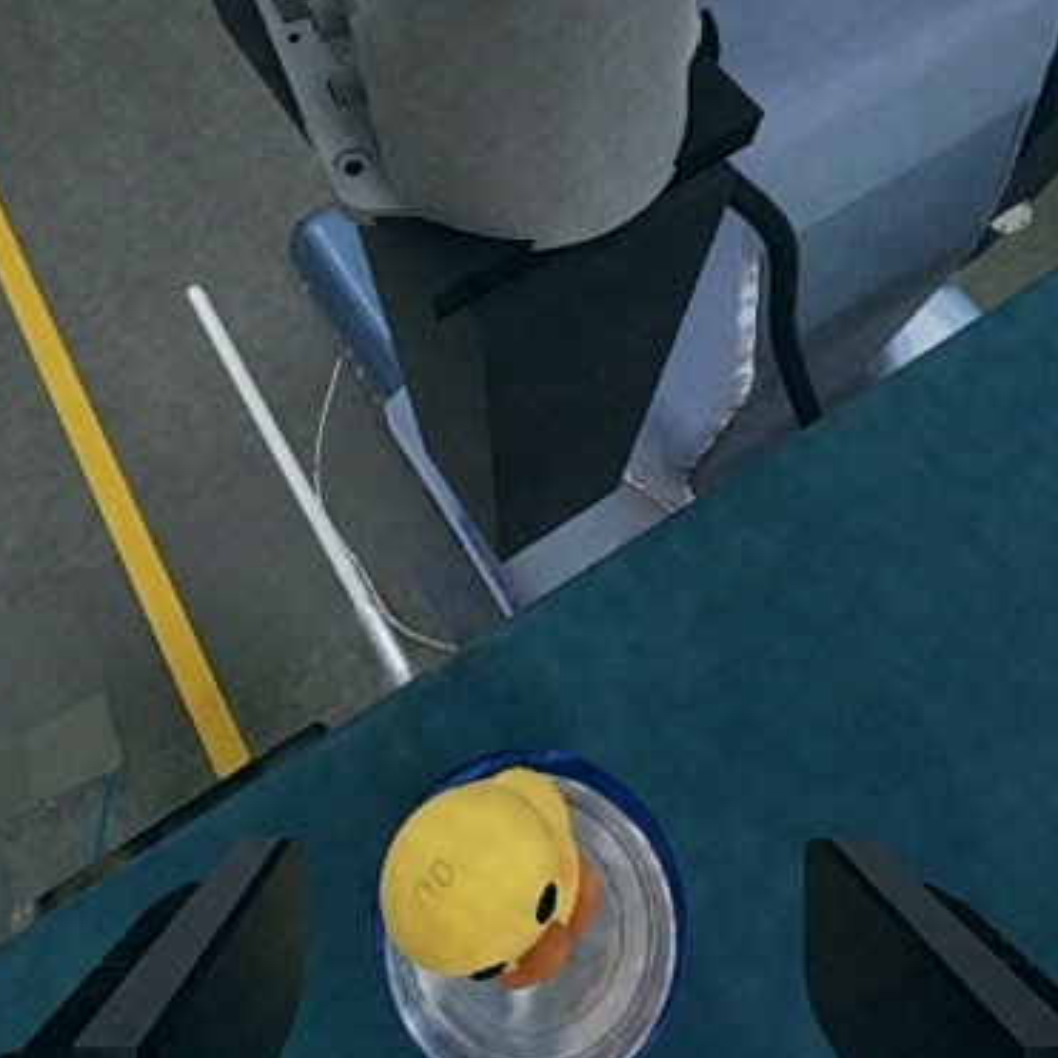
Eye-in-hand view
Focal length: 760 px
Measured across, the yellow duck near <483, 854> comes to 33 millimeters.
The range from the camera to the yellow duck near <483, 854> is 117 millimeters.
